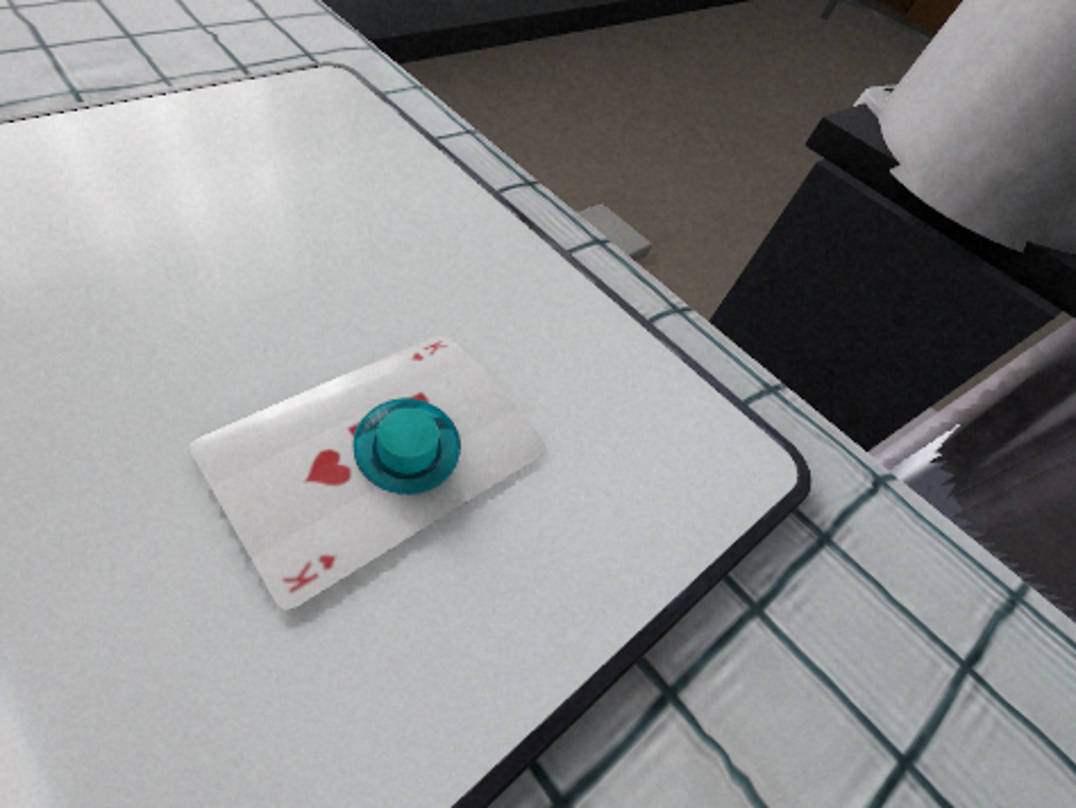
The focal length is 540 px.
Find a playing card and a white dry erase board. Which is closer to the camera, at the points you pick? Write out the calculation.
Playing card: pixel (332, 509), depth ~ 14.1 cm
White dry erase board: pixel (119, 720), depth ~ 11.3 cm
Comparison: 11.3 < 14.1
Answer: white dry erase board
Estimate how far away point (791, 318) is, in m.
0.362
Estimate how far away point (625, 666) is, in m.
0.132
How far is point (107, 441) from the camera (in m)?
0.146
